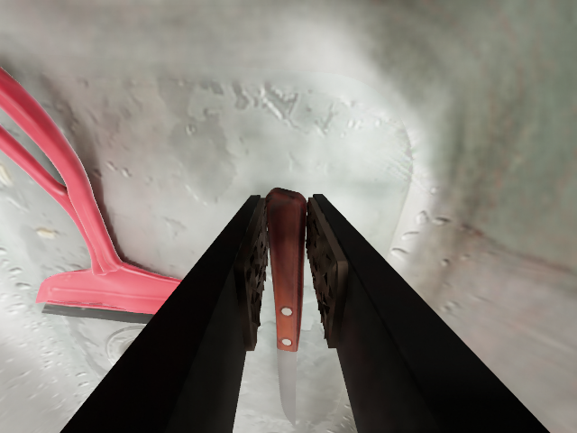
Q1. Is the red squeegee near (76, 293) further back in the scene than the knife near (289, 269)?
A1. Yes

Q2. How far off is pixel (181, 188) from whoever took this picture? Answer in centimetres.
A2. 11.2 centimetres

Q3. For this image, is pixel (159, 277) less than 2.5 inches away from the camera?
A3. No

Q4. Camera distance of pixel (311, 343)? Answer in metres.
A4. 0.167 metres

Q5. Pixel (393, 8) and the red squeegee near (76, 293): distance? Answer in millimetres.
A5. 262 millimetres

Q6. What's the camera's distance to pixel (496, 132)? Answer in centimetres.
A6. 8.5 centimetres

